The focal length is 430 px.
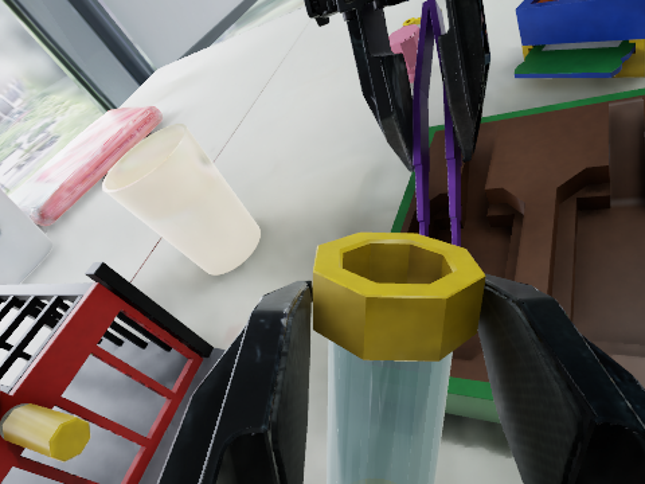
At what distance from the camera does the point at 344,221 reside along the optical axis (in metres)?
0.280

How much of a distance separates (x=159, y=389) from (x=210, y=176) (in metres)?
0.126

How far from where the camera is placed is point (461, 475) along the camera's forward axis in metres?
0.152

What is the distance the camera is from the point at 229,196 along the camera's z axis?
0.289m

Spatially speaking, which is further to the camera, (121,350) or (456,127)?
(121,350)

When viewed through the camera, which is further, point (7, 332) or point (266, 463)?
point (7, 332)

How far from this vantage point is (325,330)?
0.291 feet

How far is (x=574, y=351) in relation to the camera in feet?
0.202

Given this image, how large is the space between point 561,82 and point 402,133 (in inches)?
5.91

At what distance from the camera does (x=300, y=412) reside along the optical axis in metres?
0.078

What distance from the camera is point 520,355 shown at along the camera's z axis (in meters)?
0.071

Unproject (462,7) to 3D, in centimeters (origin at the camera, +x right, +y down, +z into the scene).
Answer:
(5.3, -8.9, 16.1)

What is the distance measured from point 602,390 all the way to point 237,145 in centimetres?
42.5

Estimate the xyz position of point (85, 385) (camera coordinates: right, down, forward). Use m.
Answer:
(-0.153, 0.093, 0.292)

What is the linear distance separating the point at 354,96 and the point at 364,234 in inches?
12.43

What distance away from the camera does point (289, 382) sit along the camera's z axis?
0.068 m

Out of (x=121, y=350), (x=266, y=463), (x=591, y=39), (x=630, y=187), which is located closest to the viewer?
(x=266, y=463)
